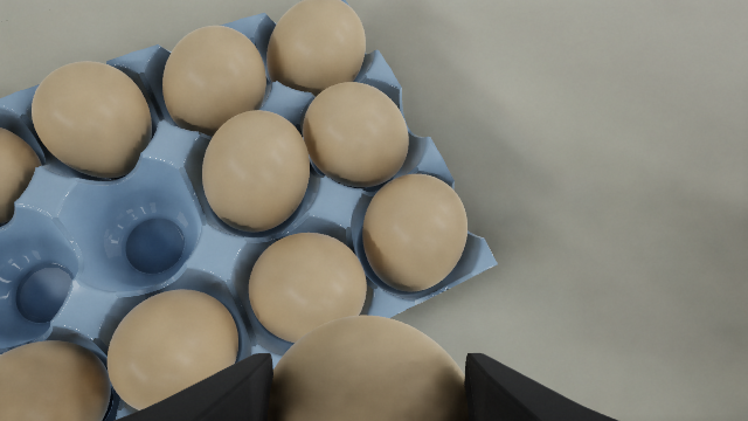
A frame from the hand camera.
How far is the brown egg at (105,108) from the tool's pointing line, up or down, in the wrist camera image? Up: 3 cm.
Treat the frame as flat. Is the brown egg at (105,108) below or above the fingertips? Above.
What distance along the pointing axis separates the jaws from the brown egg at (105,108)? ~13 cm.
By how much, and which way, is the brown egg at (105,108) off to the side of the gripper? Left: 10 cm.
